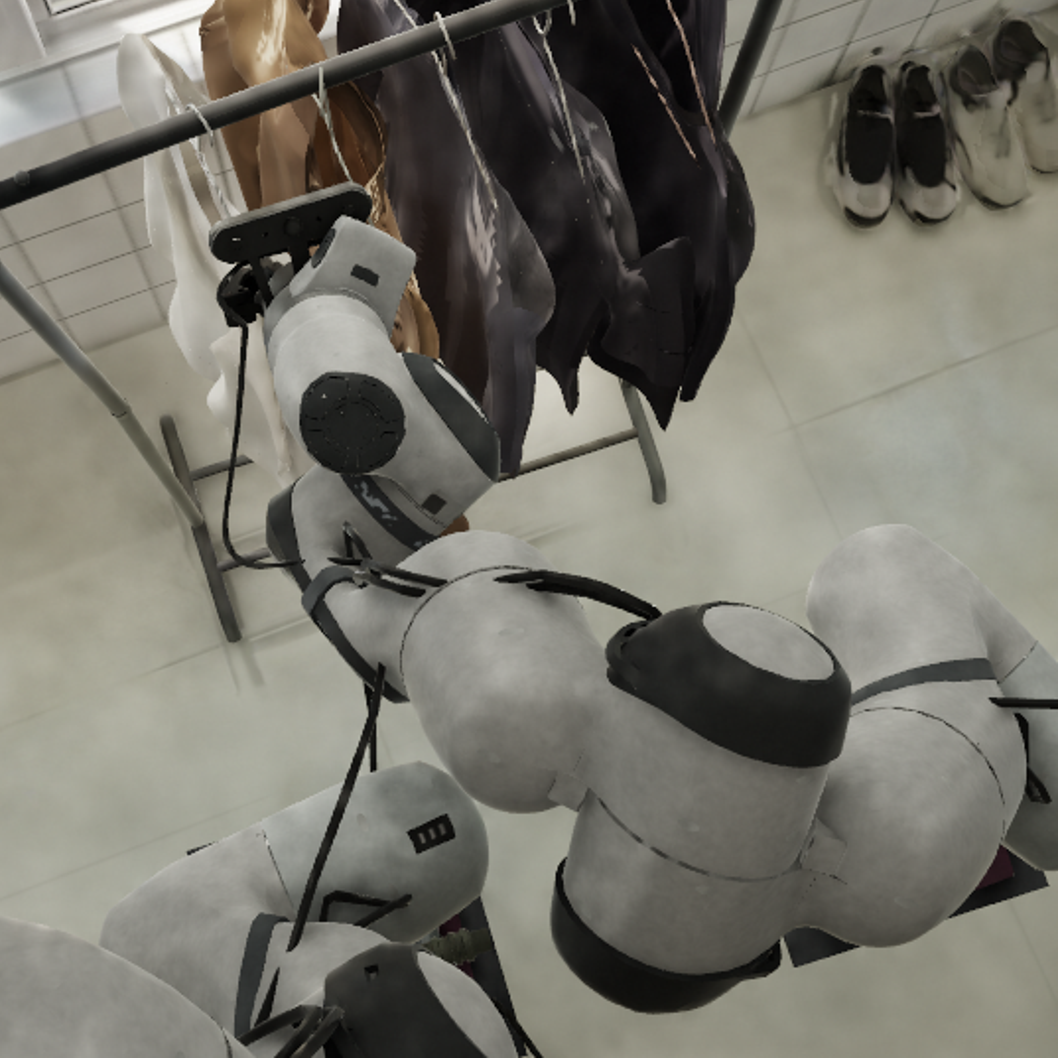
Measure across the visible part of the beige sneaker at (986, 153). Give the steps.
Physical size ≈ 27.6 cm
Edges: (955, 53), (1004, 208)
Size in pixels = √((1004 − 955)² + (208 − 53)²) = 163 px
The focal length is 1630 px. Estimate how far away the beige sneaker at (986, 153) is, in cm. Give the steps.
Depth = focal length × physical size ÷ size in pixels = 1630 × 27.6 ÷ 163 = 276.0 cm
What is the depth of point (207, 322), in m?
1.839
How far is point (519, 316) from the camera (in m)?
1.534
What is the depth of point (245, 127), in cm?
192.0
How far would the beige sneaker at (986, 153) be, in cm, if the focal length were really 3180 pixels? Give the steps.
Depth = focal length × physical size ÷ size in pixels = 3180 × 27.6 ÷ 163 = 538.5 cm
